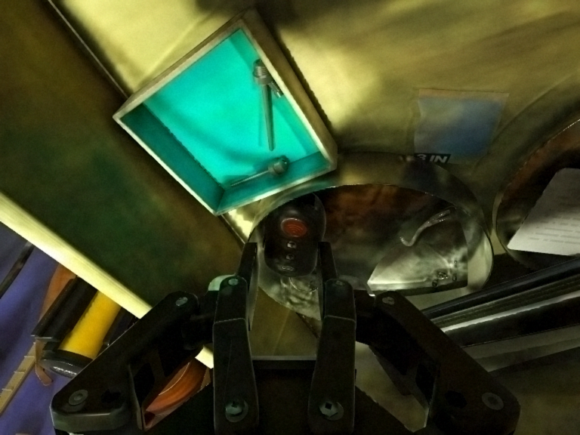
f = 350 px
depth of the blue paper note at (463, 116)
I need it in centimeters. 14.1
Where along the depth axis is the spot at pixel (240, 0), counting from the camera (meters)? 0.124
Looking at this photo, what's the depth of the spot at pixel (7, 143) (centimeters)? 11.2
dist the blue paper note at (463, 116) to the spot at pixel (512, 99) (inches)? 0.7
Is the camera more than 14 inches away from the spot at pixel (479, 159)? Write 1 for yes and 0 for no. 0
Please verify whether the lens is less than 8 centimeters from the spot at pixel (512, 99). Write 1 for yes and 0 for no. 0
